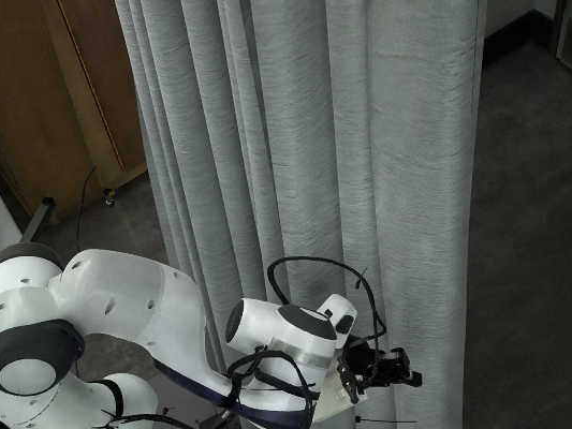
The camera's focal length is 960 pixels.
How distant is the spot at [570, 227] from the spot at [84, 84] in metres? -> 1.57 m
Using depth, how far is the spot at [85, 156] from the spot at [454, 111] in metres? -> 2.04 m
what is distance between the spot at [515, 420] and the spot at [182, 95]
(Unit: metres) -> 1.58 m
